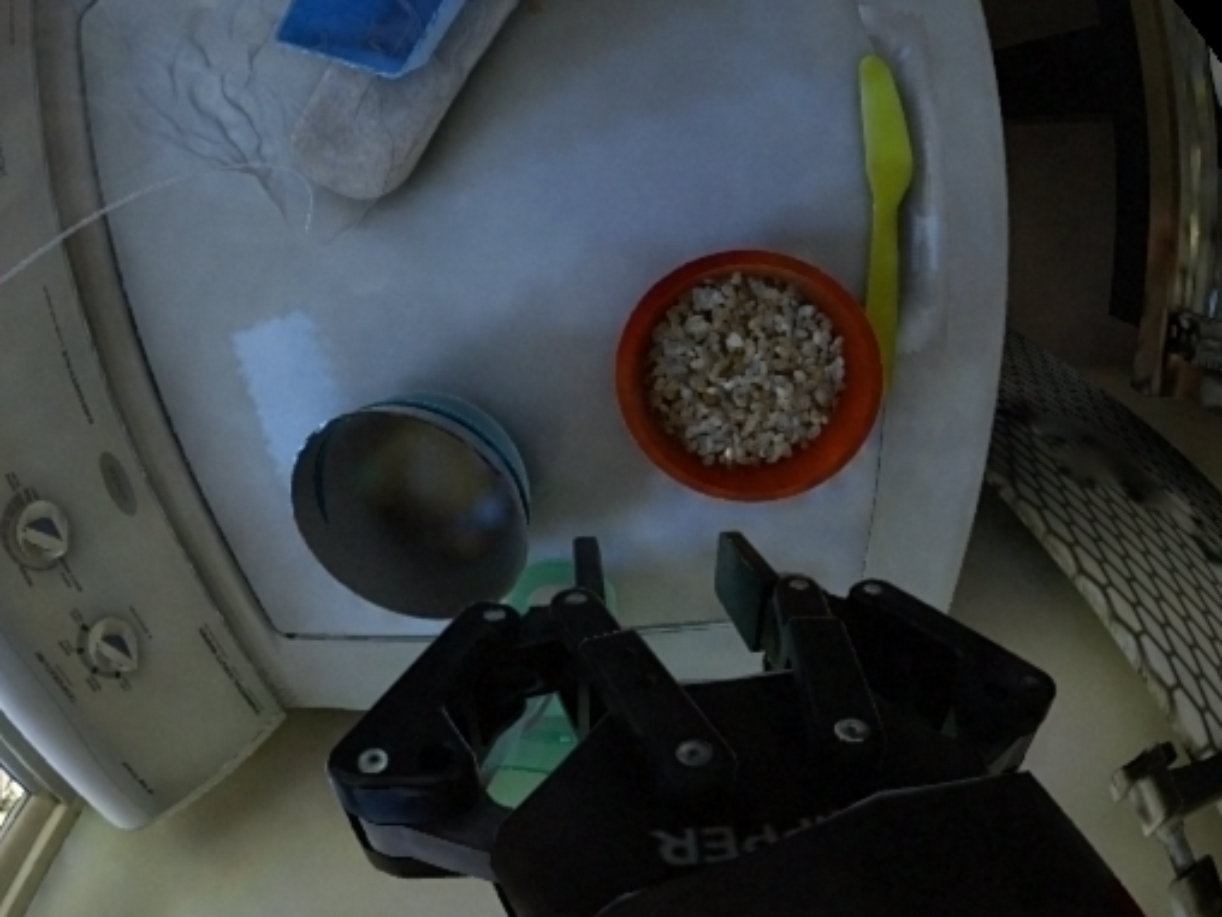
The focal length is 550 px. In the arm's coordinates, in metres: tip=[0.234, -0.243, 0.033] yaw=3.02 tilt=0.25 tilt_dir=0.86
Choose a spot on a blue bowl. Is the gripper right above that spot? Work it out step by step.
Blue bowl: pixel (470, 417)
Going straight down, the gripper lands at: (650, 456)
Gap right in the picture ≈ -0.079 m
Gap up in the picture ≈ 0.015 m
Picture right, in the arm's axes = (cos(yaw), sin(yaw)) = (cos(3.02), sin(3.02)) = (-0.993, 0.121)
Picture up, in the arm's axes = (-sin(yaw), cos(yaw)) = (-0.121, -0.993)
Move = gap right · picture right + gap up · picture up = -0.079 · (-0.993, 0.121) + 0.015 · (-0.121, -0.993) = (0.077, -0.024) m
Target = tip + move = (0.234, -0.243) + (0.077, -0.024) = (0.311, -0.267) m
Distance to move = √(0.077² + (-0.024)²) = 0.081 m
Lined up (within 0.02 m)? 0.081 ≥ 0.02, so no
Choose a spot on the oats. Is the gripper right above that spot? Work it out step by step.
Oats: pixel (732, 371)
Going straight down, the gripper lands at: (650, 456)
Gap right in the picture ≈ 0.035 m
Gap up in the picture ≈ 0.035 m
Picture right, in the arm's axes = (cos(yaw), sin(yaw)) = (cos(3.02), sin(3.02)) = (-0.993, 0.121)
Picture up, in the arm's axes = (-sin(yaw), cos(yaw)) = (-0.121, -0.993)
Move = gap right · picture right + gap up · picture up = 0.035 · (-0.993, 0.121) + 0.035 · (-0.121, -0.993) = (-0.039, -0.031) m
Target = tip + move = (0.234, -0.243) + (-0.039, -0.031) = (0.195, -0.274) m
Distance to move = √((-0.039)² + (-0.031)²) = 0.050 m
Lined up (within 0.02 m)? 0.050 ≥ 0.02, so no
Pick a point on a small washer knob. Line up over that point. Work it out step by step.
Small washer knob: pixel (37, 528)
Going straight down, the gripper lands at: (650, 456)
Gap right in the picture ≈ -0.358 m
Gap up in the picture ≈ -0.019 m
Picture right, in the arm's axes = (cos(yaw), sin(yaw)) = (cos(3.02), sin(3.02)) = (-0.993, 0.121)
Picture up, in the arm's axes = (-sin(yaw), cos(yaw)) = (-0.121, -0.993)
Move = gap right · picture right + gap up · picture up = -0.358 · (-0.993, 0.121) + (-0.019) · (-0.121, -0.993) = (0.358, -0.024) m
Target = tip + move = (0.234, -0.243) + (0.358, -0.024) = (0.592, -0.267) m
Distance to move = √(0.358² + (-0.024)²) = 0.359 m
Lined up already (within 0.02 m)? 0.359 ≥ 0.02, so no
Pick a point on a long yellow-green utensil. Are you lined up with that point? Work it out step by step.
Long yellow-green utensil: pixel (888, 167)
Going straight down, the gripper lands at: (650, 456)
Gap right in the picture ≈ 0.111 m
Gap up in the picture ≈ 0.137 m
Picture right, in the arm's axes = (cos(yaw), sin(yaw)) = (cos(3.02), sin(3.02)) = (-0.993, 0.121)
Picture up, in the arm's axes = (-sin(yaw), cos(yaw)) = (-0.121, -0.993)
Move = gap right · picture right + gap up · picture up = 0.111 · (-0.993, 0.121) + 0.137 · (-0.121, -0.993) = (-0.127, -0.123) m
Target = tip + move = (0.234, -0.243) + (-0.127, -0.123) = (0.107, -0.366) m
Distance to move = √((-0.127)² + (-0.123)²) = 0.177 m
Lined up (within 0.02 m)? 0.177 ≥ 0.02, so no
